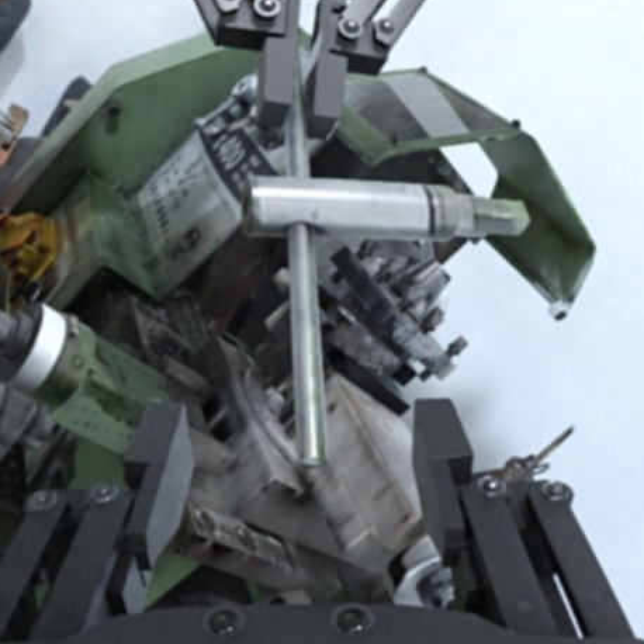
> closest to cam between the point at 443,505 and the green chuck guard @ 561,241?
point at 443,505
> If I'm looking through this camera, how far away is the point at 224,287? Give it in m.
0.523
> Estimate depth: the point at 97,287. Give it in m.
0.494
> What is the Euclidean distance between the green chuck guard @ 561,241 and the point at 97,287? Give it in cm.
34.6
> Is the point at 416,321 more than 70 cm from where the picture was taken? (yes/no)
No.
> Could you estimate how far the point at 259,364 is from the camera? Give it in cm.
37.1
